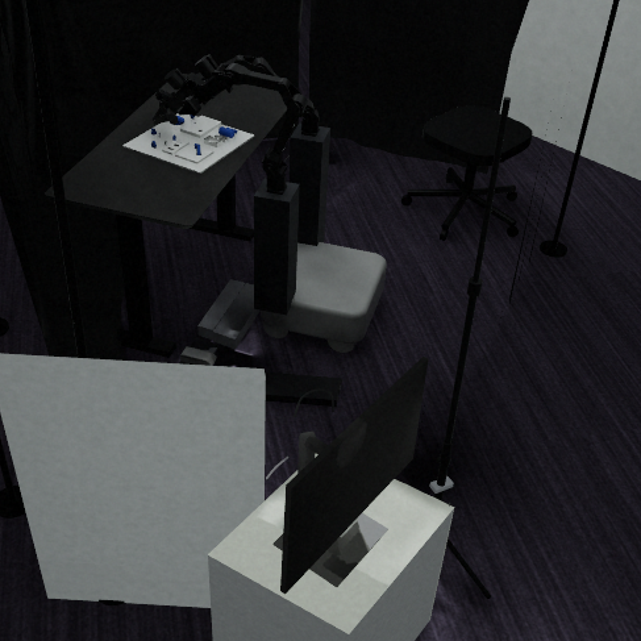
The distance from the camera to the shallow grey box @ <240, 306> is 3.91 m.
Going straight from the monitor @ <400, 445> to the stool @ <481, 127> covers 2.61 m.
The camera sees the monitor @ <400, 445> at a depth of 2.27 m.
